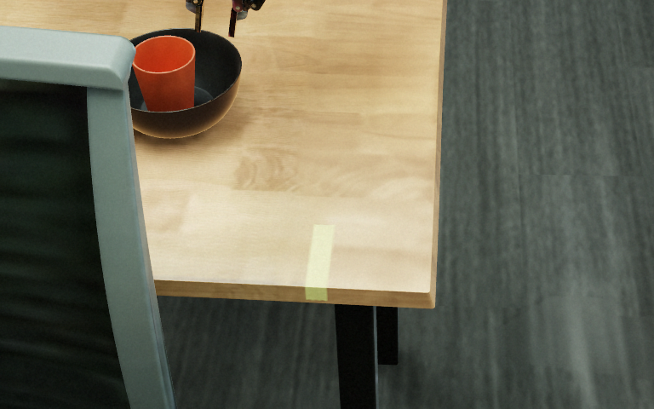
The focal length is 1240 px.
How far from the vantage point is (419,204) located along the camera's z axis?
1406mm

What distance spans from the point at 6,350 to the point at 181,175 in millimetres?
305

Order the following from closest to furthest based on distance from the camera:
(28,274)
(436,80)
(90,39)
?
(90,39)
(28,274)
(436,80)

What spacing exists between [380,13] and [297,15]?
0.11 meters

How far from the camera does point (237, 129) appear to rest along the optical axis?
1520 mm

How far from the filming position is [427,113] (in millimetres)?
1526

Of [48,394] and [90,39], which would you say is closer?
[90,39]

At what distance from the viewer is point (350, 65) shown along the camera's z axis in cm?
160.7

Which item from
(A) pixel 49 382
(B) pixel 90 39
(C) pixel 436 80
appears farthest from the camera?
(C) pixel 436 80

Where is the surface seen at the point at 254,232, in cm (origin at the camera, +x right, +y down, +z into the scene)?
(-8.1, 3.1, 138.5)

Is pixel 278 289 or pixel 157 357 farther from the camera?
pixel 278 289

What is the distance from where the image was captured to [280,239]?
1374 millimetres

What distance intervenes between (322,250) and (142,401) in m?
0.26

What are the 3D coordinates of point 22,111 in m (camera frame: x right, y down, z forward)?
(-0.275, -0.084, 1.124)

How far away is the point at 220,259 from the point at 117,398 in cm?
19.0

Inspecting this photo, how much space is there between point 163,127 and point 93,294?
32.2cm

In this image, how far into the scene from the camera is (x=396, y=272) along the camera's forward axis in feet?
4.36

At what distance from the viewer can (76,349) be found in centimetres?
124.5

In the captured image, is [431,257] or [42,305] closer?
[42,305]

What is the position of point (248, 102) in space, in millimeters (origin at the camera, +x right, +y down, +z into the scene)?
(-99, -127, 1558)

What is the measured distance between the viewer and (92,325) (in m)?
1.22

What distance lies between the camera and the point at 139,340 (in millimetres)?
1200

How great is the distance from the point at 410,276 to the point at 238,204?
0.23 meters
